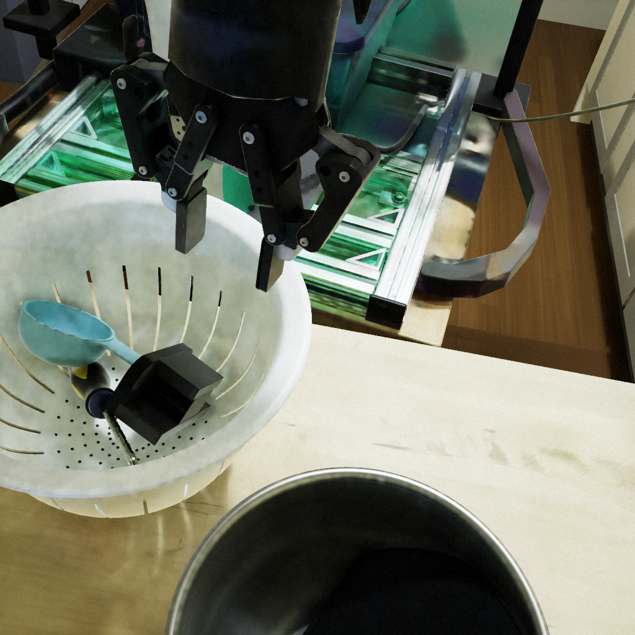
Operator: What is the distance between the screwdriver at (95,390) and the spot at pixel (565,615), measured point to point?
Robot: I'd say 38.1cm.
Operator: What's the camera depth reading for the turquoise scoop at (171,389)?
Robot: Maybe 52.5cm.
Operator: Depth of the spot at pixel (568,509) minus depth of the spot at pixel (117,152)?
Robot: Approximately -28.9cm.
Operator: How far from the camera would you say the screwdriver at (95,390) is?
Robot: The depth is 52.1cm.
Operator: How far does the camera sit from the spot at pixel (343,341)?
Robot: 68.1cm, roughly.
